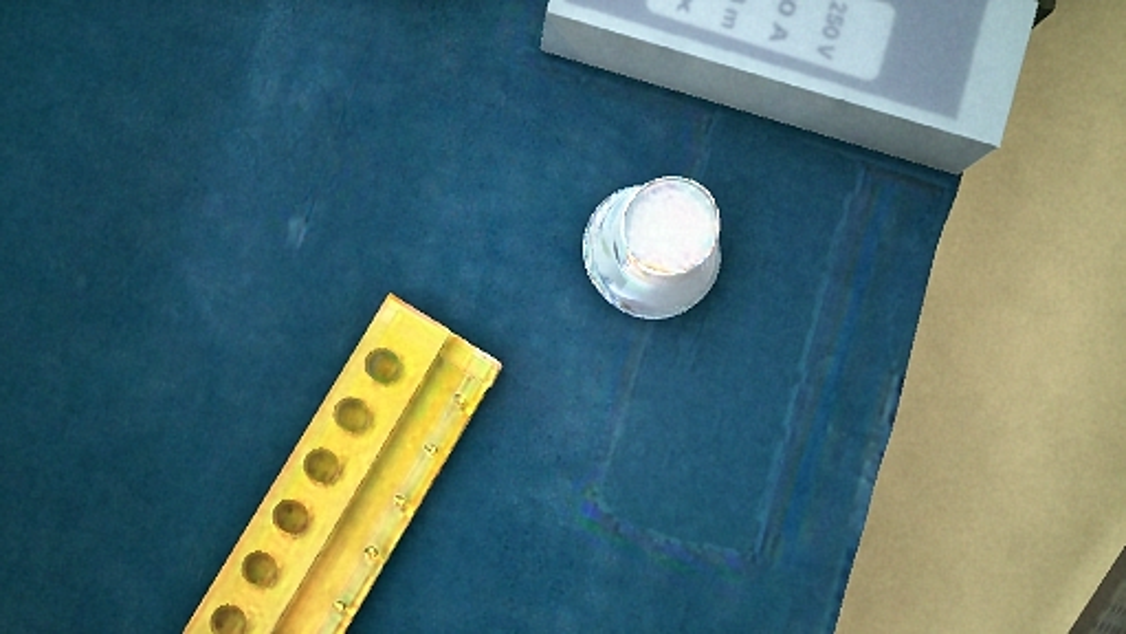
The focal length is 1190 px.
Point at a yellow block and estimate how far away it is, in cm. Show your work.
Position in the image: (341, 544)
Endpoints: (286, 462), (402, 533)
Span in the image = √((402 − 286)² + (533 − 462)²) = 136 px
Actual span ≈ 7.3 cm
Distance from the camera = focal length × actual span ÷ span in the image = 1190 × 7.3 ÷ 136 = 63.9 cm
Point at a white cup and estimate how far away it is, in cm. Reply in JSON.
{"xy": [667, 252], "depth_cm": 59.0}
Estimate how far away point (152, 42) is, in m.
0.685
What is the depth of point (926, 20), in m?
0.629
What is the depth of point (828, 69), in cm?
62.5
